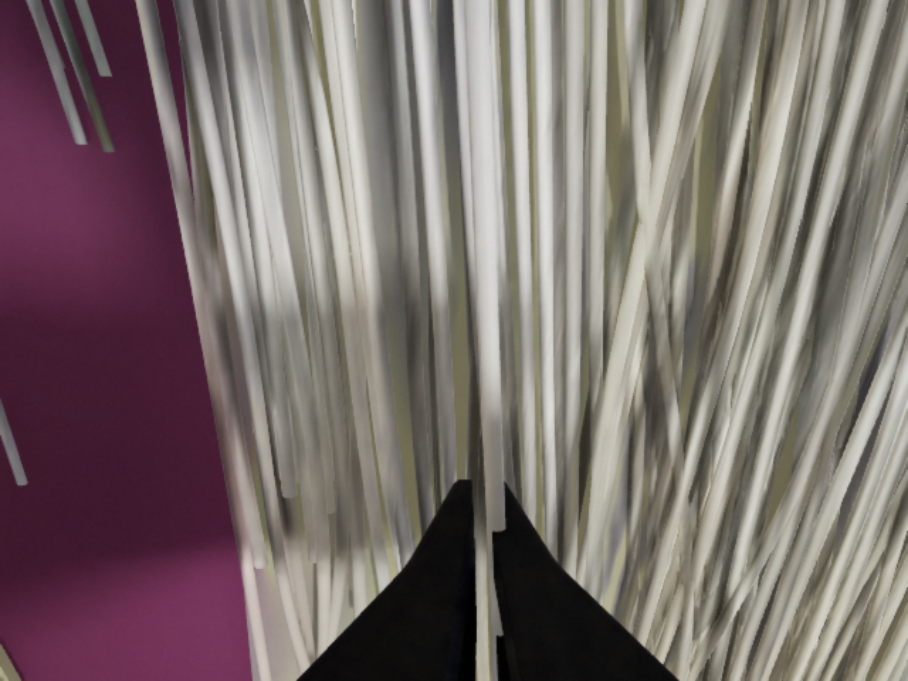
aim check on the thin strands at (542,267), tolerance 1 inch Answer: nope
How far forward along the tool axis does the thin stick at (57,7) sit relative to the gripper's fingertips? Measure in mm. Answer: The thin stick at (57,7) is 18 millimeters ahead.
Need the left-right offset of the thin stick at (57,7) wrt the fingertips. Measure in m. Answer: 0.068 meters left.
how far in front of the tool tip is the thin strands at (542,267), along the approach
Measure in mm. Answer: The thin strands at (542,267): 15 millimeters.
